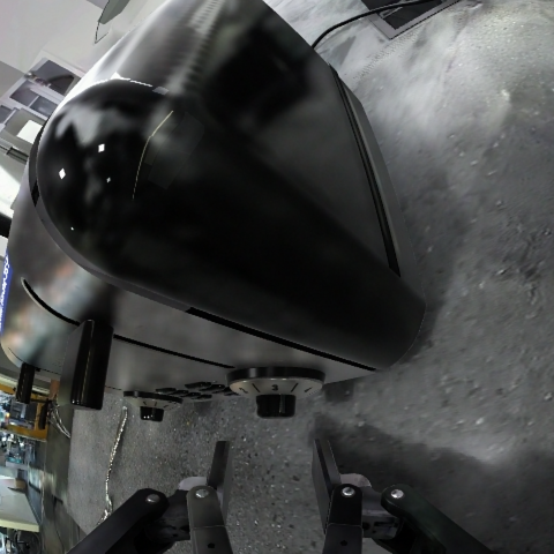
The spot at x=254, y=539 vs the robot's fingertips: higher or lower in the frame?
Lower.
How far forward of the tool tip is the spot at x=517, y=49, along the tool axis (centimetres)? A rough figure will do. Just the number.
3
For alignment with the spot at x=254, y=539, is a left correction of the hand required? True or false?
True.
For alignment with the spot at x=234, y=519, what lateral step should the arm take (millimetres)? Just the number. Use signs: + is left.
27
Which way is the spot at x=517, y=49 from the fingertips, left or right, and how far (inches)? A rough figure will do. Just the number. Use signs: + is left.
-8
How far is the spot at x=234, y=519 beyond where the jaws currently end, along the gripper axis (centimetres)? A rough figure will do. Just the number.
4
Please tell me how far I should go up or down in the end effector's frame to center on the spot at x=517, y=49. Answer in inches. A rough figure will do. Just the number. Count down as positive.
-11
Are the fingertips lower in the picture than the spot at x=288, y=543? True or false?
False.
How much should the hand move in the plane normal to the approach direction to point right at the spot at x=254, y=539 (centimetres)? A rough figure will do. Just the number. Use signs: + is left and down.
1, 10
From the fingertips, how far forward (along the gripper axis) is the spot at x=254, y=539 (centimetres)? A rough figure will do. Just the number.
2
